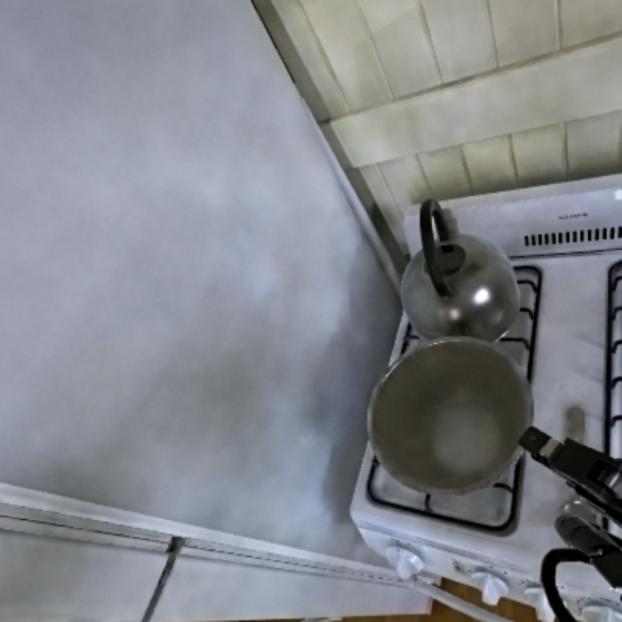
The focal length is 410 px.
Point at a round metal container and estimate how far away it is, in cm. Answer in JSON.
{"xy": [468, 420], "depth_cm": 62.3}
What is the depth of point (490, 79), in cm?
60.5
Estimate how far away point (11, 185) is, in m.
0.327
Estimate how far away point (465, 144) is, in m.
0.727
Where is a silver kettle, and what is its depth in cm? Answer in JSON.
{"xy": [451, 303], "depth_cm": 60.7}
